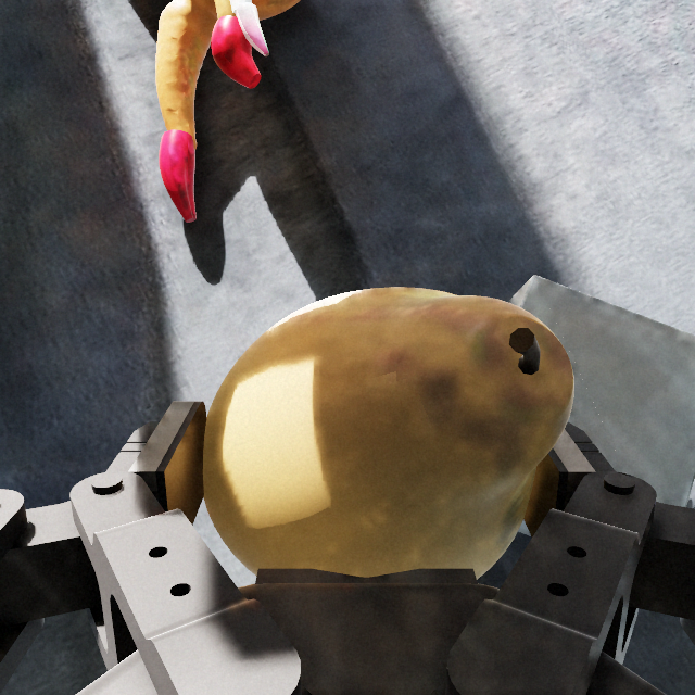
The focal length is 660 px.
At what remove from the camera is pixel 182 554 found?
87 mm

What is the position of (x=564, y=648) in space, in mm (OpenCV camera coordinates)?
(22, 31, 68)

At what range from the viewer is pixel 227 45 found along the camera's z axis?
258mm

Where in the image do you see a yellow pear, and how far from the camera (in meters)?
(390, 433), 0.110 meters

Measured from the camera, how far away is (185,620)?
7.5 cm

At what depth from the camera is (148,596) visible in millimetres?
79

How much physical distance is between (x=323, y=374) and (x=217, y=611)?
5.7 centimetres

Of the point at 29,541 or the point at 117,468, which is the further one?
the point at 117,468

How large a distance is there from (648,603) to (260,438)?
7.6 centimetres

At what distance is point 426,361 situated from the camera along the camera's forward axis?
0.343 ft

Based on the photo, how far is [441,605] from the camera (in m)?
0.09

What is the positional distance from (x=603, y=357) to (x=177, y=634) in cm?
17.0

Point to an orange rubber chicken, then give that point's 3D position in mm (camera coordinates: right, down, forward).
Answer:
(177, 148), at (-73, -85, 283)

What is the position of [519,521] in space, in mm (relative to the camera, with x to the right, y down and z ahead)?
(36, 37, 140)

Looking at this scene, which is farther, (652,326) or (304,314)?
(652,326)

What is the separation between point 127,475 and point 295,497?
32mm

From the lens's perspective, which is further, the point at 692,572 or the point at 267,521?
the point at 267,521

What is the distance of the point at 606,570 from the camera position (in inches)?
3.31

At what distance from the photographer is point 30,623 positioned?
0.365ft
